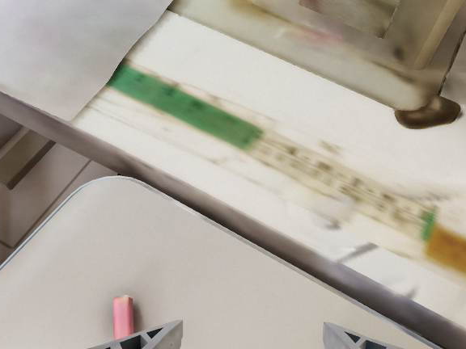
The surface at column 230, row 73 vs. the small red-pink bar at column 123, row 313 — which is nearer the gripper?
the small red-pink bar at column 123, row 313
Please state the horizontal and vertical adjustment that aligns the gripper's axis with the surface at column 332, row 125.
right by 45 mm; up by 45 mm
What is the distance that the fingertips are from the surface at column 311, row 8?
238 mm
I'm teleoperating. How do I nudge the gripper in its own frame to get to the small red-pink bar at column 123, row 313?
left by 59 mm; down by 36 mm; forward by 88 mm
